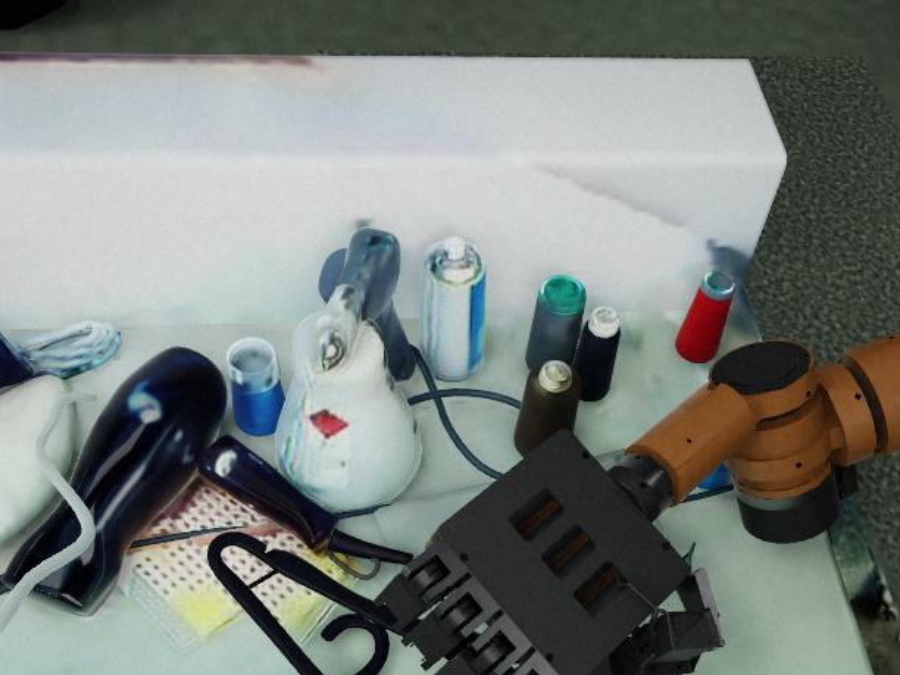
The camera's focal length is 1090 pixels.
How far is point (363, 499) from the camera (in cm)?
87.8
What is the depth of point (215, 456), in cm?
85.1
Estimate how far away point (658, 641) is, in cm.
67.5
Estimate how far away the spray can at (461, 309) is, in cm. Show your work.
Real span ≈ 5.5 cm
Edge pixels: (420, 308), (485, 310)
Apparent span = √((485 - 420)² + (310 - 308)²) = 65 px
Distance from the camera = focal length · real span / apparent span = 1090 · 5.5 / 65 = 92.2 cm
